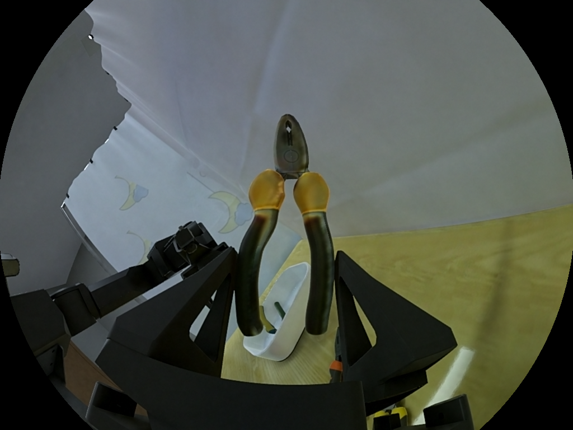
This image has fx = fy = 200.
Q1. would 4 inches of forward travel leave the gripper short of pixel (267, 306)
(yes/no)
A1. yes

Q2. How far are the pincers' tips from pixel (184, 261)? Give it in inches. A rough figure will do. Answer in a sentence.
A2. The gap is 17 inches.

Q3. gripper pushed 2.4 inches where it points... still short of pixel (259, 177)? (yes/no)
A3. no

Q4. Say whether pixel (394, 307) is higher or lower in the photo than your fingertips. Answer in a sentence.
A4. Pixel (394, 307) is lower in the photo.

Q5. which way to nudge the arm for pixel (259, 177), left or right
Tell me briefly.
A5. Left.

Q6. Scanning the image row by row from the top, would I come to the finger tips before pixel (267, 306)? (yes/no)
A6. Yes.

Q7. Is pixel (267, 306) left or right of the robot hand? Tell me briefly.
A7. Left, as far as I can tell.

